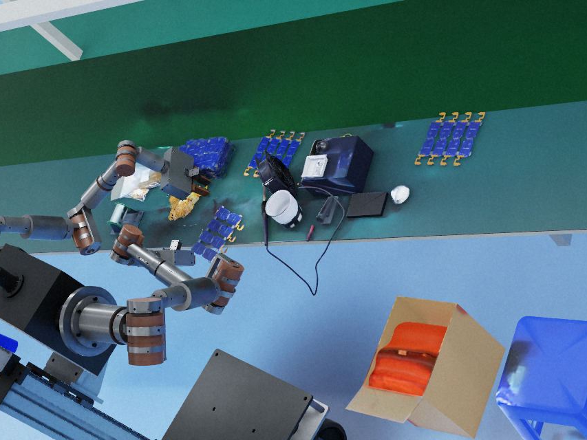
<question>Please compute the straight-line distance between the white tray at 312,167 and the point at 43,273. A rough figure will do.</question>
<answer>81 cm</answer>
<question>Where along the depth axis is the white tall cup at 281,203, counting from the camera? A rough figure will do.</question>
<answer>354 cm</answer>
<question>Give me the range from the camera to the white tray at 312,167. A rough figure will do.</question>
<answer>346 cm</answer>
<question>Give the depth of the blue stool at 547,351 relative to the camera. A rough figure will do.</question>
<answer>321 cm</answer>
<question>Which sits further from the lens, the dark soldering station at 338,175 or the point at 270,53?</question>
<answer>The point at 270,53</answer>
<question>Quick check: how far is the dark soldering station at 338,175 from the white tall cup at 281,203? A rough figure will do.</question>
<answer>23 cm</answer>
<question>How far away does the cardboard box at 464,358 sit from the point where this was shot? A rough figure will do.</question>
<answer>365 cm</answer>
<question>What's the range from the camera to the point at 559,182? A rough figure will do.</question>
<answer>305 cm</answer>
